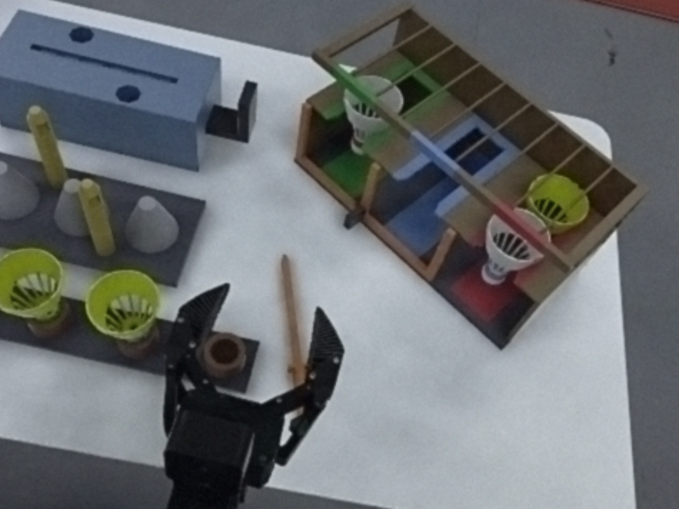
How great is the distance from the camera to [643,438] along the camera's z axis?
5.246 ft

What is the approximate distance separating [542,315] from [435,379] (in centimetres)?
16.4

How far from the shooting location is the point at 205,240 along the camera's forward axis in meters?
0.803

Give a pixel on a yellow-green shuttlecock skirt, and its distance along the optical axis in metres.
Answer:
(99,306), 0.656 metres

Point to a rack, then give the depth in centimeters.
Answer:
[433, 192], 88.0 centimeters

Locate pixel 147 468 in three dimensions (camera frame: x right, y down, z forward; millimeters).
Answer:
(-397, 444, 1414)

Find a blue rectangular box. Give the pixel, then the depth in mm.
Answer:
[156, 89], 795 mm

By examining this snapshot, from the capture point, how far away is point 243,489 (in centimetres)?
48.9

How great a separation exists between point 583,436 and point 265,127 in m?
0.542

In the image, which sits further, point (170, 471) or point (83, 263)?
point (83, 263)

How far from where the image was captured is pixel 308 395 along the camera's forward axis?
1.802 ft

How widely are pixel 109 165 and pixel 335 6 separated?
163.0 centimetres

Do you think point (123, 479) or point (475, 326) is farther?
point (123, 479)

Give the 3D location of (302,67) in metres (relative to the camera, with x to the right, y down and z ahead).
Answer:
(-0.052, -0.261, 0.975)

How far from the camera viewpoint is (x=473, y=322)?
78.6 cm

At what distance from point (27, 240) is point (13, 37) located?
0.242 m

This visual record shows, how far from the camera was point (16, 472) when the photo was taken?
4.516 ft

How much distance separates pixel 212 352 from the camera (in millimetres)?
713

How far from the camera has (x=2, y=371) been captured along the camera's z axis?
690 mm
